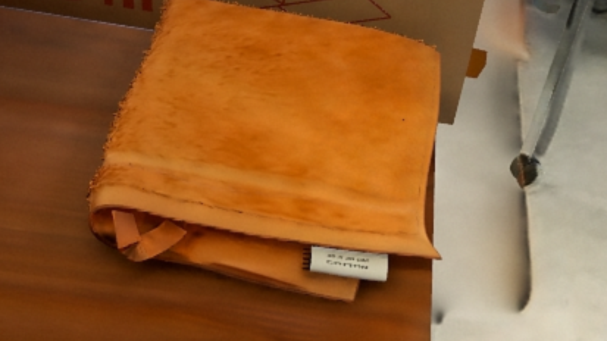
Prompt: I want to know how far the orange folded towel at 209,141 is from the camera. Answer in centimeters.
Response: ~44.0 cm.

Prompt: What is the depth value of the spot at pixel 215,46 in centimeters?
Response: ~48.5 cm.

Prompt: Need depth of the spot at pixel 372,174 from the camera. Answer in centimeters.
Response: ~44.1 cm.

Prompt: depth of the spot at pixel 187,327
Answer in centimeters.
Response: ~40.6 cm.

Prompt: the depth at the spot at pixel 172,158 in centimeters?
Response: ~43.0 cm.

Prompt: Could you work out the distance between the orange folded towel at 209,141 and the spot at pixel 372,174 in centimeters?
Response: ~8.8 cm.

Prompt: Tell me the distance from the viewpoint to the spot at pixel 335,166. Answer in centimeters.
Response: ~44.0 cm.

